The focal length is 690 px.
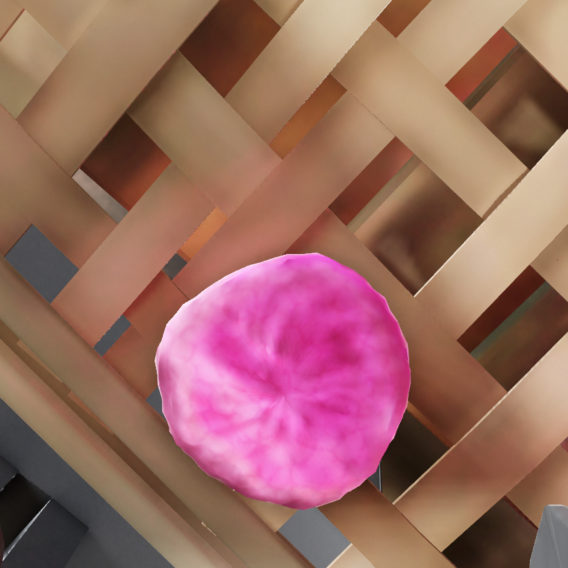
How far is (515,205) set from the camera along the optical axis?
0.170 metres

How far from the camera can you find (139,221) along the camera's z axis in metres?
0.176

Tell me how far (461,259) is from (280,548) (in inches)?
3.53

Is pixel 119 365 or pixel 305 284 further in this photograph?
pixel 119 365

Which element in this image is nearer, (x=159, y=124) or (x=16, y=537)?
(x=159, y=124)

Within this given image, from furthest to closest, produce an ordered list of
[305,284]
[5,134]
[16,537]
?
[16,537]
[5,134]
[305,284]

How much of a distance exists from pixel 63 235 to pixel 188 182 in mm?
35

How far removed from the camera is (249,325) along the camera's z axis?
0.505ft

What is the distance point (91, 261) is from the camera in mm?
178

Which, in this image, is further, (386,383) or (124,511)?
(124,511)

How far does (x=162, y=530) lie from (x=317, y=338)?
7.3cm

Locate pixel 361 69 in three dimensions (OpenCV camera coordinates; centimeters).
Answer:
(1.9, -5.1, 16.7)

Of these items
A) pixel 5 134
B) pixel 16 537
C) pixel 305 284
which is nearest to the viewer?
pixel 305 284

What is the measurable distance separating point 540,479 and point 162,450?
100 millimetres

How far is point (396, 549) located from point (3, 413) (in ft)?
1.996

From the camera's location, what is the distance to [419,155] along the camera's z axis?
0.170 m

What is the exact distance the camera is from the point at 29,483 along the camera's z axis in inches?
28.28

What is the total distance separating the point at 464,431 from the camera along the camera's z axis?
0.183 m

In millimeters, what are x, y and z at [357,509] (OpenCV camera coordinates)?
(20, 61, 188)

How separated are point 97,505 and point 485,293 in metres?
0.637

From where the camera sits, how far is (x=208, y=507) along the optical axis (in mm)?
183

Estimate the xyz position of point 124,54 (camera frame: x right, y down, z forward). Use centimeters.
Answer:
(-3.9, -5.6, 16.8)

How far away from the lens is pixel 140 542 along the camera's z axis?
2.374 ft
